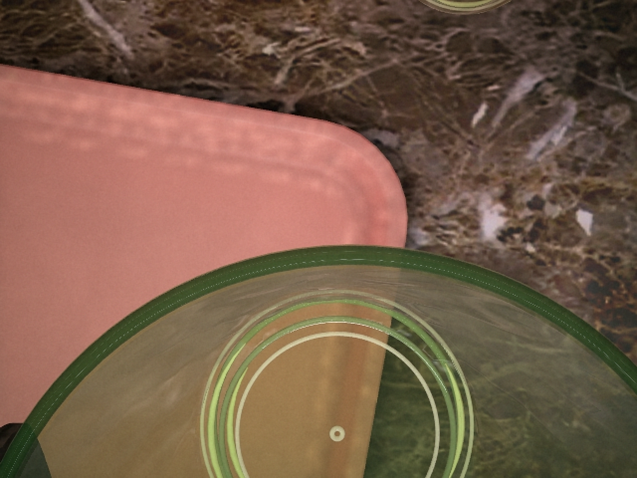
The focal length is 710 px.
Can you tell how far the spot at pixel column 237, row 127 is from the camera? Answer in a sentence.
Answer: The z-distance from the camera to the spot at pixel column 237, row 127 is 9 inches.
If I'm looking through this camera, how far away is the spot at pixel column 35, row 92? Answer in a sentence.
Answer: Measured from the camera, the spot at pixel column 35, row 92 is 9 inches away.
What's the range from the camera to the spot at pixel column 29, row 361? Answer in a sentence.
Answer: The camera depth at the spot at pixel column 29, row 361 is 9 inches.
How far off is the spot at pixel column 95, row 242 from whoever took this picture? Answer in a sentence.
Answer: The camera is separated from the spot at pixel column 95, row 242 by 9 inches.
